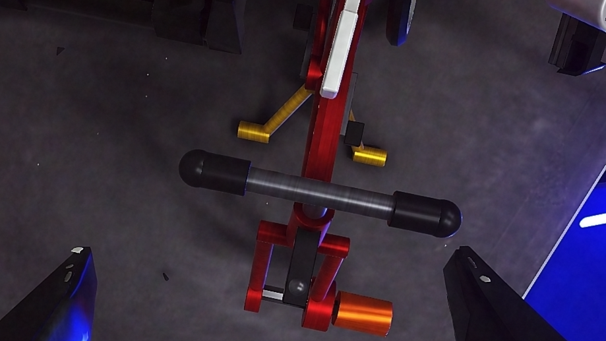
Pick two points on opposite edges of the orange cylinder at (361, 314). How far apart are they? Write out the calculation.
Actual size ≈ 1.4 cm
Edge pixels: (358, 331), (366, 296)
Size in pixels = √((366 − 358)² + (331 − 296)²) = 36 px
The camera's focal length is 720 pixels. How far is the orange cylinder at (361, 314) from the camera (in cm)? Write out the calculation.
Depth = focal length × actual size ÷ size in pixels = 720 × 1.4 ÷ 36 = 28.0 cm
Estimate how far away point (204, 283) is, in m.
0.341
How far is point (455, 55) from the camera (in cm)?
34.1
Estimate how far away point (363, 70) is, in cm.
34.1
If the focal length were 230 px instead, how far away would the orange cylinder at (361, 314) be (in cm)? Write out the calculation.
Depth = focal length × actual size ÷ size in pixels = 230 × 1.4 ÷ 36 = 8.9 cm
